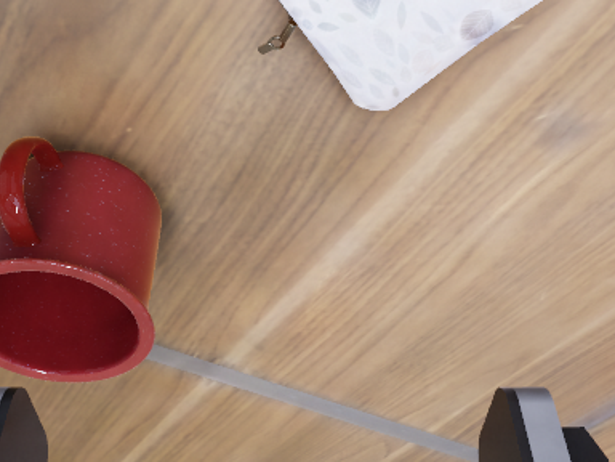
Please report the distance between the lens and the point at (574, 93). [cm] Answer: approximately 34.6 cm
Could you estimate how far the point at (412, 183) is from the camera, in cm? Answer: approximately 38.6 cm
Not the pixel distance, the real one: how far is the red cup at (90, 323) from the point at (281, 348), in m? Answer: approximately 0.144 m
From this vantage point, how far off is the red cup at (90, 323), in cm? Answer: approximately 38.5 cm
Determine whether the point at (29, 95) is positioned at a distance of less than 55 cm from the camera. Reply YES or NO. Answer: YES
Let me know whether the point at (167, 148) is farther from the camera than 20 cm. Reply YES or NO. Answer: YES
